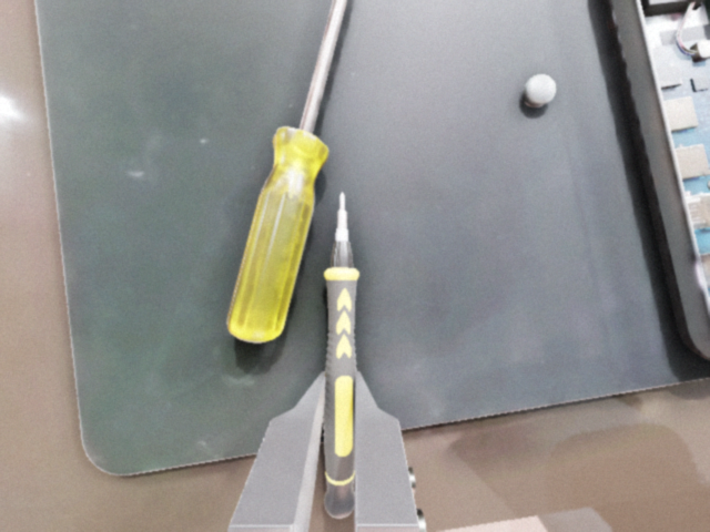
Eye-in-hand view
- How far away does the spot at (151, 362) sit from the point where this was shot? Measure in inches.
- The depth is 4.5 inches.
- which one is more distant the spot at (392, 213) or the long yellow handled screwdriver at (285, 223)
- Farther: the spot at (392, 213)
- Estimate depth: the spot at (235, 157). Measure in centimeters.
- 11.8 centimeters, roughly.
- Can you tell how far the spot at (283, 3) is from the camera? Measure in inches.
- The spot at (283, 3) sits about 4.8 inches away.
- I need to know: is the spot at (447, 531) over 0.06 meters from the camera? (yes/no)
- Yes
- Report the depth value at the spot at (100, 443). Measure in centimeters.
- Maybe 11.1 centimeters.
